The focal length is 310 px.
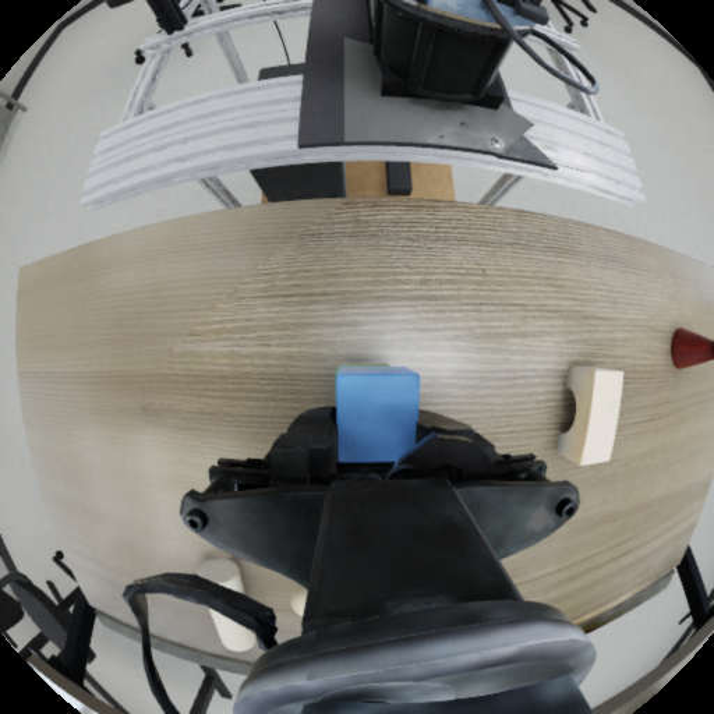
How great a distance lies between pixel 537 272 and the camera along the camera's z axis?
0.567 ft

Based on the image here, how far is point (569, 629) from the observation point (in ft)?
0.050

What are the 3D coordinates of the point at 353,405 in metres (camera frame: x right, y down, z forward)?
(-0.001, 0.016, 0.102)

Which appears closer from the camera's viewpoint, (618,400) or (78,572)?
(618,400)

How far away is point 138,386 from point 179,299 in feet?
0.223

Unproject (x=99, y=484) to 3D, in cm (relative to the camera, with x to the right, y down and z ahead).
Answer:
(-21.4, 10.6, 18.0)

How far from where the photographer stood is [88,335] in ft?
0.570

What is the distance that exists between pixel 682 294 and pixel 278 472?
13.98 inches

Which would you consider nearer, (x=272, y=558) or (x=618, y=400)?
(x=272, y=558)

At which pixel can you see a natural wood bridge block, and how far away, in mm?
(593, 410), 148 mm

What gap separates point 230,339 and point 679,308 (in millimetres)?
377

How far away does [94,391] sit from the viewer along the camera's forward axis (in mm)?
176

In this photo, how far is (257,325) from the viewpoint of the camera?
17.4cm

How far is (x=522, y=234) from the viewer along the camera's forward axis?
0.171m

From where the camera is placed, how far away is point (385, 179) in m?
0.700

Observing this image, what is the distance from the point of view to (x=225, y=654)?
0.191 m

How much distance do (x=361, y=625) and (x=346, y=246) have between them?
0.176 meters
